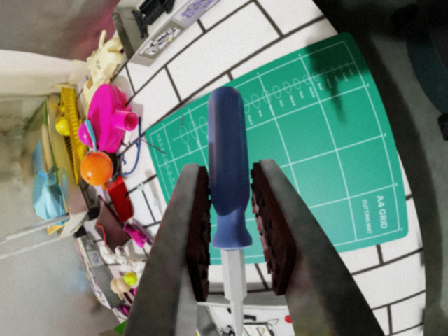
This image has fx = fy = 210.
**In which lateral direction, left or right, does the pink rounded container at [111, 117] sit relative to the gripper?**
Left.

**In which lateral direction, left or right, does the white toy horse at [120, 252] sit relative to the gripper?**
Left.

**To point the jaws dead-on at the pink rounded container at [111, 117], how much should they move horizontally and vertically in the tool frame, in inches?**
Left by 6.6 in, down by 0.5 in.

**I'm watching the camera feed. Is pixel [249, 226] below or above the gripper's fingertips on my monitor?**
Below.

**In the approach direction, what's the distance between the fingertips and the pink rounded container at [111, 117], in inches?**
9.5 in.

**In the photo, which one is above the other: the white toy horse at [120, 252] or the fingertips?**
The fingertips.

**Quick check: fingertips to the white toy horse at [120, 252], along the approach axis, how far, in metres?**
0.203 m.

